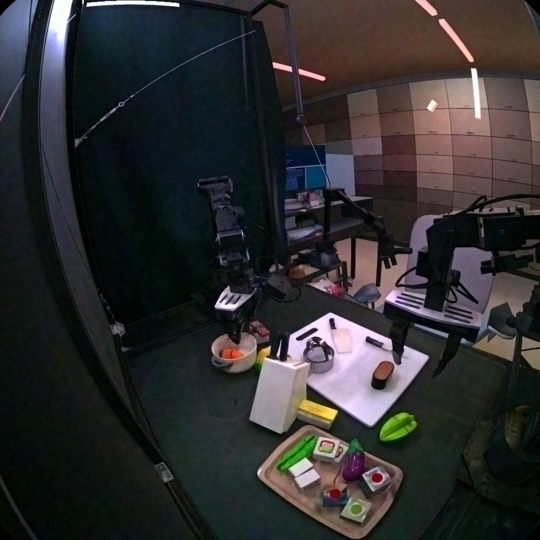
How far away does point (71,91) sit from the point where this was shot? Give it in inches. Format: JSON

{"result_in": 19.0}

Roughly how far is the white knife holder near (282,392) from the yellow block near (312,408) in the actual scene? Give it in inches. Format: JSON

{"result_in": 3.2}

Given point (235,218) and the white knife holder near (282,392), return the one closer to the camera. Format: JSON

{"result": "white knife holder near (282,392)"}

How much more remote from the camera is point (211,202) than the yellow block near (312,408)? Give it in inches. Format: JSON

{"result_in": 6.0}

How far is point (55,322) to point (211,202)? Give it in inches. Format: JSON

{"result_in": 18.4}

Camera distance of point (530,308)? Give it in inches. Format: JSON

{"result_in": 19.5}

Point (55,322): how much farther than point (37,415)? Give it in inches. Format: JSON

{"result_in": 4.1}

What's the range from the camera to point (128,88)? Give it in inches. Format: JSON

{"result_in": 24.6}

